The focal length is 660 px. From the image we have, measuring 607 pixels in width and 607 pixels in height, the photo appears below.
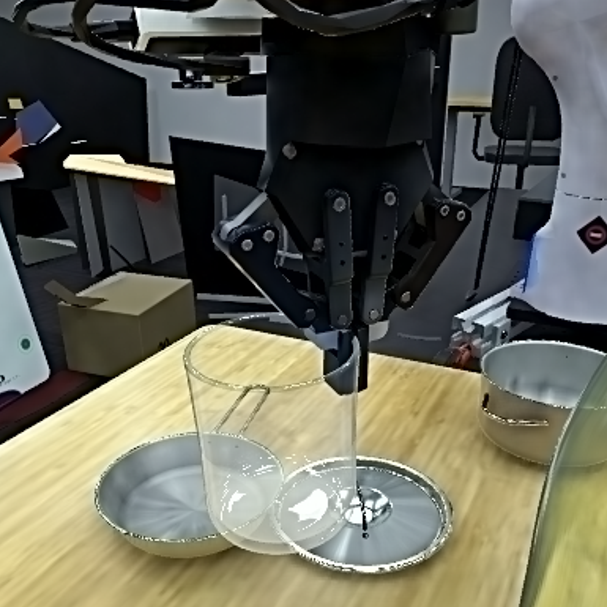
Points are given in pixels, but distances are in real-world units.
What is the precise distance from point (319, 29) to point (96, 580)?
1.072 feet

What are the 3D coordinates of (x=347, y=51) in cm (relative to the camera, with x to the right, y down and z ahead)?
(1.7, -9.5, 26.2)

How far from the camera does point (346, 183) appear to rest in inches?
11.87

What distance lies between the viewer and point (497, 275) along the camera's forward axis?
3.699ft

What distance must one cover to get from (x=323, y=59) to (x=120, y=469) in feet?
1.009

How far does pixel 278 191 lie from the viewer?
0.290 metres

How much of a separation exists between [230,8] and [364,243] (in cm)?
12.2

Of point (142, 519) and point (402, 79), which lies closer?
point (402, 79)

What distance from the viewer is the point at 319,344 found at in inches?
12.88

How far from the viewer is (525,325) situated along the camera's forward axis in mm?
875

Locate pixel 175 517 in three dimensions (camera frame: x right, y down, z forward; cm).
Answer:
(-8.4, 14.2, 42.8)

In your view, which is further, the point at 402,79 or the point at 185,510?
the point at 185,510

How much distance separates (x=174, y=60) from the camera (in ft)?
0.960

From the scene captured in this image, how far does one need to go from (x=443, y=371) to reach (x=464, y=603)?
0.301 metres

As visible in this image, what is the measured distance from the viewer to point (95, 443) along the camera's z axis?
518 mm

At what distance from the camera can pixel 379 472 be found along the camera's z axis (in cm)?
47.3

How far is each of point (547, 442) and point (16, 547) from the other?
36.4 centimetres

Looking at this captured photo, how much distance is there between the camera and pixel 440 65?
1.102 m

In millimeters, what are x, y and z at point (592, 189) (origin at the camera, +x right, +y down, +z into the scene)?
(320, -123, 744)

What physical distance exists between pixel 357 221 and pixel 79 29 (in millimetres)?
136
